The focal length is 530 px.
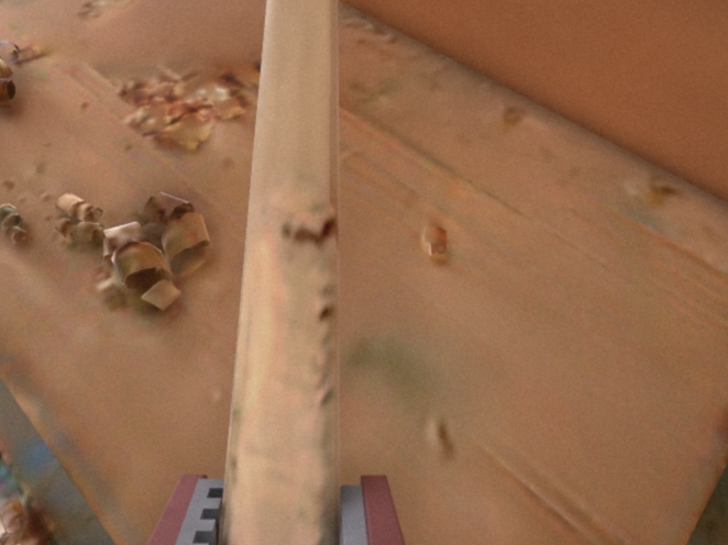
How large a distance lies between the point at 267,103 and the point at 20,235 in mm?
119

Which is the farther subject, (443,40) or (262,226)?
(443,40)

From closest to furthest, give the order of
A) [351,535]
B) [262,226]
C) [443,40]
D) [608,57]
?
[351,535] < [262,226] < [608,57] < [443,40]

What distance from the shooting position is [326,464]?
76 mm

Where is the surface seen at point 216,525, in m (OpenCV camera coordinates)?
(-0.020, 0.033, 0.072)

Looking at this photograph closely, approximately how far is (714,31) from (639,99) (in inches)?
1.25

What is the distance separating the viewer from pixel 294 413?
78 mm

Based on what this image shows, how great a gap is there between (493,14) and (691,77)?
7.2 cm

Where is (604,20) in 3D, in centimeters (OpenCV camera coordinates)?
(8.0, -8.5, 17.9)

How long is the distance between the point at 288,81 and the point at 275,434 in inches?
2.89

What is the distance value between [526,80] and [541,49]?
1.5 cm

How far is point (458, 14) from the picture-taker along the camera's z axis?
8.44 inches

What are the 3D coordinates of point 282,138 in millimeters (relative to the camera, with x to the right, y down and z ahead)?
(-17, -27, 104)

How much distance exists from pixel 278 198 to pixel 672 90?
15.2cm

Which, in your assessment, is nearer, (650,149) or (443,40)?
(650,149)

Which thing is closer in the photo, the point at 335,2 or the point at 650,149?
the point at 335,2

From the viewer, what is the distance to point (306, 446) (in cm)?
7.6

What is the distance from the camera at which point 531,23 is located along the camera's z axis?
0.644 feet

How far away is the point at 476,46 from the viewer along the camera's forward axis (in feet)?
0.72

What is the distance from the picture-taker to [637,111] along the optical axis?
0.19 metres

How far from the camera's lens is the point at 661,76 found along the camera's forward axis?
179 mm

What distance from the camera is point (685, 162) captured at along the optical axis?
19.4 centimetres

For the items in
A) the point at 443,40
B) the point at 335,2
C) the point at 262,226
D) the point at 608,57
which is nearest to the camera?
the point at 262,226
